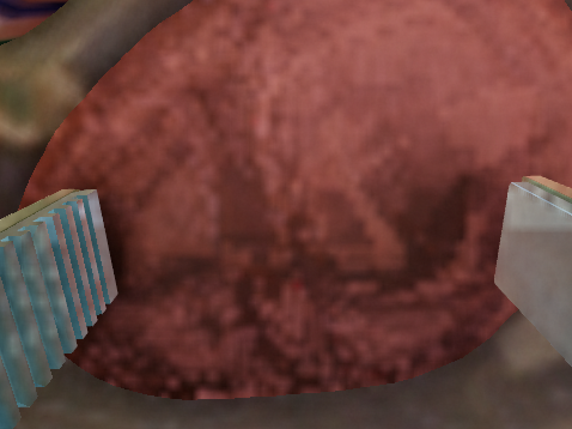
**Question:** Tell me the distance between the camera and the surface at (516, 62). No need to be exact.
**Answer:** around 9 centimetres

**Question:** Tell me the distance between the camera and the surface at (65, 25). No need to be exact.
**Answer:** around 11 centimetres

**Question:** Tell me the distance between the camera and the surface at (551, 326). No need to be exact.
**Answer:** around 7 centimetres

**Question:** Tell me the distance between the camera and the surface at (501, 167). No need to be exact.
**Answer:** around 10 centimetres

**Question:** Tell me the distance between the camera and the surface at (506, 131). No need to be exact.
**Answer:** around 9 centimetres

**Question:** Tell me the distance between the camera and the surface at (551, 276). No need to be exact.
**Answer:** around 7 centimetres

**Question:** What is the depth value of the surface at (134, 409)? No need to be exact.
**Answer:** around 15 centimetres

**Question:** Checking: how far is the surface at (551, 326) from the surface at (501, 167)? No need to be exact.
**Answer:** around 4 centimetres

